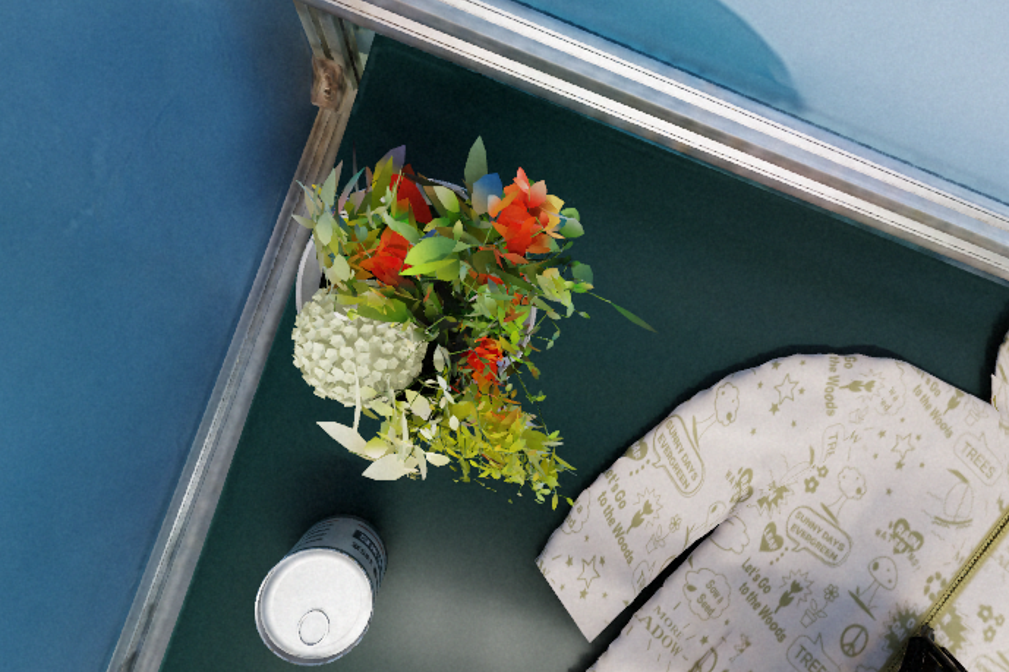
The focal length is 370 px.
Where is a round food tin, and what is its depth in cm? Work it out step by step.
Location: (328, 565)
Opposite edges: (287, 554), (367, 630)
Span in pixels = sqrt((367 - 287)**2 + (630 - 554)**2) = 110 px
True span ~ 7.3 cm
Depth = focal length * true span / span in pixels = 370 * 7.3 / 110 = 24.6 cm
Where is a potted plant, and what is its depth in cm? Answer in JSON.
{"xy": [442, 325], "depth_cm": 16.7}
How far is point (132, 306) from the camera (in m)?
0.236
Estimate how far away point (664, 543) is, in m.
0.314
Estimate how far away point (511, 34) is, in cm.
23.6
